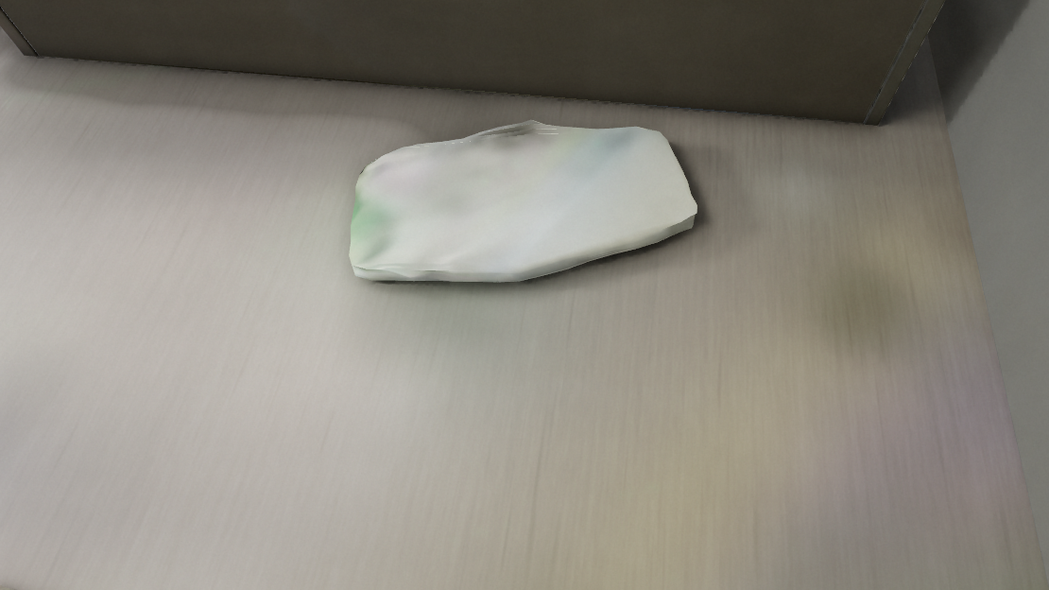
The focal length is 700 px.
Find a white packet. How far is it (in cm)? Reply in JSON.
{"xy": [497, 224], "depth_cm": 29.9}
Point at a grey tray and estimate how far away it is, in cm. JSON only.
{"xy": [352, 4], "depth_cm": 31.3}
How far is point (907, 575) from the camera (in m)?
0.24
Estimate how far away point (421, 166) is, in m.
0.31
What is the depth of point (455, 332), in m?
0.28
